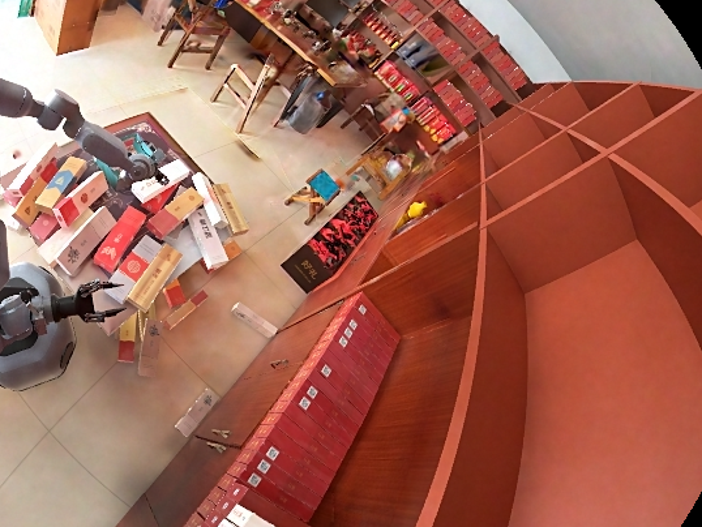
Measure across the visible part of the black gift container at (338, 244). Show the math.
Actual span: about 29.0 cm
Edges: (318, 227), (348, 256)
Apparent span = sqrt((348 - 318)^2 + (256 - 227)^2) = 42 px
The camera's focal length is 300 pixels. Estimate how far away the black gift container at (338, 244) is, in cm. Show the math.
Distance from the camera = focal length * actual span / apparent span = 300 * 29.0 / 42 = 207.1 cm
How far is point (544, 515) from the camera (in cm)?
33.2
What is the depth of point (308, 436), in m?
0.86
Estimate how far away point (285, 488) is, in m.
0.74
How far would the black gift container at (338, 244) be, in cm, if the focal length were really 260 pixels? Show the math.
Distance from the camera = focal length * actual span / apparent span = 260 * 29.0 / 42 = 179.5 cm
